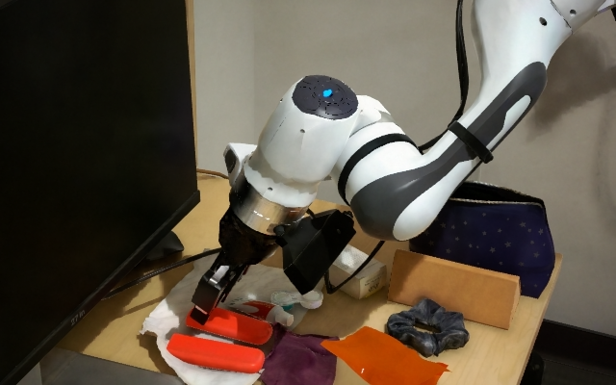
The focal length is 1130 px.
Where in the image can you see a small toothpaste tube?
(261, 311)

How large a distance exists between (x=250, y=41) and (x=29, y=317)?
4.856ft

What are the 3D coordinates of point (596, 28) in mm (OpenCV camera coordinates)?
(558, -318, 2178)

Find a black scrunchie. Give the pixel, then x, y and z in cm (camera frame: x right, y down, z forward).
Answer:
(402, 332), at (11.5, 17.1, 137.0)

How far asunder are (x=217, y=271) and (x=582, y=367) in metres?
1.481

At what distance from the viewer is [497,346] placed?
138.6cm

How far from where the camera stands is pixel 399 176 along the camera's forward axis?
1197 mm

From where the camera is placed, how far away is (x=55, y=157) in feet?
3.428

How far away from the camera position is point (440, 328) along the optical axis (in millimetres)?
1390

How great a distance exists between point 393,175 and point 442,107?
1210mm

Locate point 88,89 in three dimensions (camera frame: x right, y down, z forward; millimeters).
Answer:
(-210, -98, 1076)

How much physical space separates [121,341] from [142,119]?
0.325 metres

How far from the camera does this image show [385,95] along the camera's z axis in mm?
2421

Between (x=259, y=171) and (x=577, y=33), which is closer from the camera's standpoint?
(x=259, y=171)

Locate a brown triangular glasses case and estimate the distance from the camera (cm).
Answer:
[437, 279], 143.1 cm

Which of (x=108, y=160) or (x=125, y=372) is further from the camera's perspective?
(x=125, y=372)

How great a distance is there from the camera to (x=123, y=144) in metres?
1.158

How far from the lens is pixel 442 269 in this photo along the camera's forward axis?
1427 millimetres

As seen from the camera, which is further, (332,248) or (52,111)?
(332,248)

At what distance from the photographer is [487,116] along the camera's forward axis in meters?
1.192
